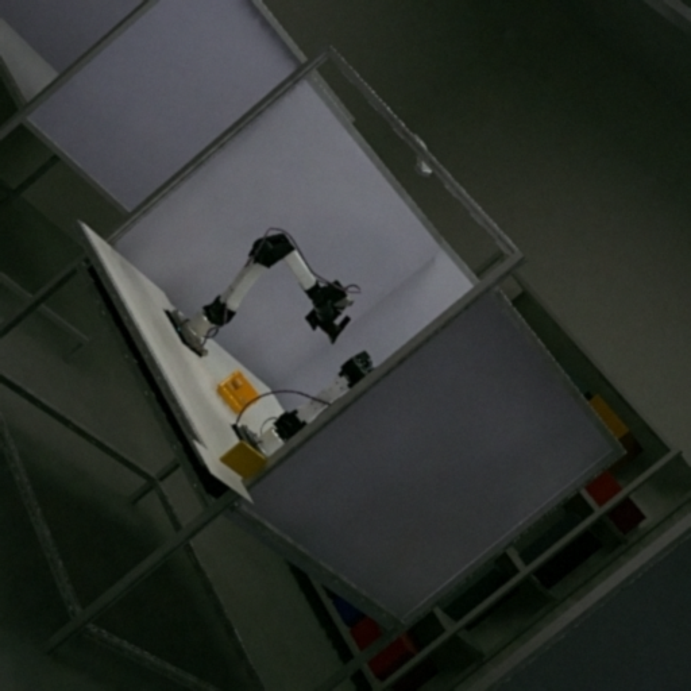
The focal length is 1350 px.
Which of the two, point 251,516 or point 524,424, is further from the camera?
point 524,424

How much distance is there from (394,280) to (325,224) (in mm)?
461

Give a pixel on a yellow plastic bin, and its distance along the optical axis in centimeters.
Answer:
[235,401], 440.7 centimeters

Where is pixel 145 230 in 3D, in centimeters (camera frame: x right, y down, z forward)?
(-69.4, -40.0, 466.7)

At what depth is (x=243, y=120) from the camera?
15.008 feet

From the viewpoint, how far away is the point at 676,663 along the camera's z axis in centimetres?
350.4

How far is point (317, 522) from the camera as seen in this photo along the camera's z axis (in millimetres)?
4092

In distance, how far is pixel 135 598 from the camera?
4808mm

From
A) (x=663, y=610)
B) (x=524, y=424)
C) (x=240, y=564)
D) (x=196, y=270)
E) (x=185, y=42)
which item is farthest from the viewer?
(x=240, y=564)

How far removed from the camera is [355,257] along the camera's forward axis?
5.180m

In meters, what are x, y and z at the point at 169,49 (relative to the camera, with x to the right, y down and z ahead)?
(-0.708, -1.190, 5.413)

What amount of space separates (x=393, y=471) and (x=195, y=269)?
1.233m

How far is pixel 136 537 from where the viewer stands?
5286mm

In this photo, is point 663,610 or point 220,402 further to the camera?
point 220,402

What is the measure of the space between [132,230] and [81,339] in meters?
1.584

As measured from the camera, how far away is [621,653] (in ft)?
10.919

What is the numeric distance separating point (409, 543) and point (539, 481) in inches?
19.25

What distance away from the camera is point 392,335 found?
5.243 m
